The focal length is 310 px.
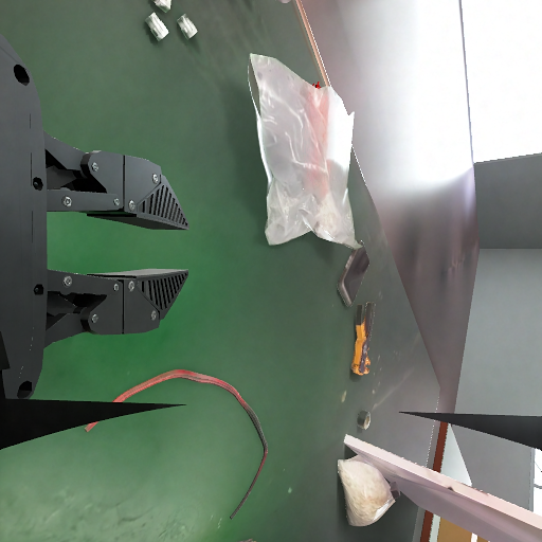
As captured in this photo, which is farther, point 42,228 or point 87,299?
point 87,299

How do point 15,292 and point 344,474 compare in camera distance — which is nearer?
point 15,292

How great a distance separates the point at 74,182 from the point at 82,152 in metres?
0.01

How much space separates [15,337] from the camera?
0.07 metres

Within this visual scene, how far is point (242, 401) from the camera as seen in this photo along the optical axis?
43.0 cm

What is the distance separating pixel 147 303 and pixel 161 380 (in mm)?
211

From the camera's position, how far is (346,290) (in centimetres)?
64.7

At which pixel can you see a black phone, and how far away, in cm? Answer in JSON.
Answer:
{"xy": [345, 288], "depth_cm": 64.2}

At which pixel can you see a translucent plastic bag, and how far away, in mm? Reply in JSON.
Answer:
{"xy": [304, 113], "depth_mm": 391}

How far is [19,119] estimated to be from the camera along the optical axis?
0.213 ft

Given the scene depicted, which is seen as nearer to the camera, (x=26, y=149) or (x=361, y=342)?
(x=26, y=149)

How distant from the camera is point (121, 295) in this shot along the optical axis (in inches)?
5.13

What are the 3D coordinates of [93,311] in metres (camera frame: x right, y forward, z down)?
(-0.065, 0.113, 0.015)

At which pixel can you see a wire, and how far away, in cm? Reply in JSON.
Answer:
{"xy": [181, 374], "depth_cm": 34.6}

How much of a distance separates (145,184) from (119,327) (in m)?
0.07

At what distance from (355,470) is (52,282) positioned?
0.77 metres

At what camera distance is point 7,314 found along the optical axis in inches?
2.50

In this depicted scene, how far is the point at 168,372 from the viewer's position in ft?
1.11

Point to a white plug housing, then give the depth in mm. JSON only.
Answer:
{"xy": [159, 34], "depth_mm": 305}

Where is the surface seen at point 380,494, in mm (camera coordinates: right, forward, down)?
(235, 654, 480)

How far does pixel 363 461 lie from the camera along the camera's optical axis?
0.70m
